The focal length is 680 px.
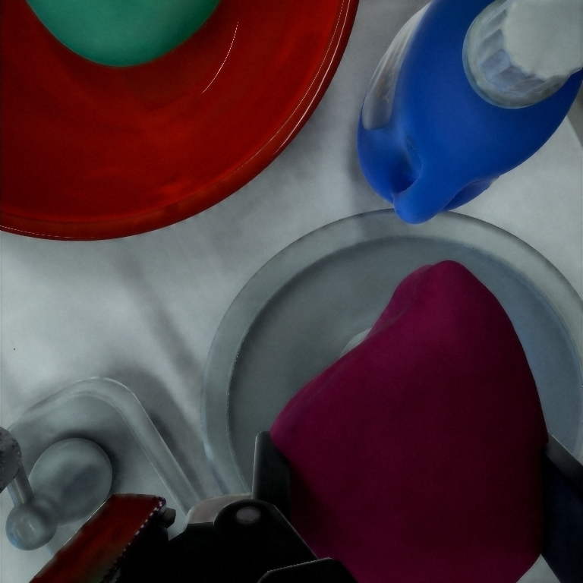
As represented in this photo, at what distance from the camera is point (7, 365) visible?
0.277m

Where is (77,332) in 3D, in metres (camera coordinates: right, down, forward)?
(-0.086, 0.017, 0.275)

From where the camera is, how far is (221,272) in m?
0.271

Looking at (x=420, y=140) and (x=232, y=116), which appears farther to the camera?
(x=232, y=116)

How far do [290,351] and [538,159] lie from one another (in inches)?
5.45

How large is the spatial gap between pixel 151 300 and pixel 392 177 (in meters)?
0.113

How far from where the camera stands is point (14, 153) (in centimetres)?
21.8

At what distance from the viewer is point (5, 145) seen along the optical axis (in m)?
0.219

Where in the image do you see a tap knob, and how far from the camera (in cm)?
[44, 498], 22.3 cm

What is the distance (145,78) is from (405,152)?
9.7 cm

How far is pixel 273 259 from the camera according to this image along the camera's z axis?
26.8 cm

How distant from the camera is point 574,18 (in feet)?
0.441

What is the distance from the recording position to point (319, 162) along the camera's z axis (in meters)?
0.264

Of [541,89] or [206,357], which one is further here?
[206,357]

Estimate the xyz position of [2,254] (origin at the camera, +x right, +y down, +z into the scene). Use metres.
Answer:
(-0.115, -0.015, 0.271)

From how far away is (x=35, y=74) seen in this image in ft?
0.766

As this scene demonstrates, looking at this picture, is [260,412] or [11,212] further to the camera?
[260,412]

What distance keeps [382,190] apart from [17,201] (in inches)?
4.50
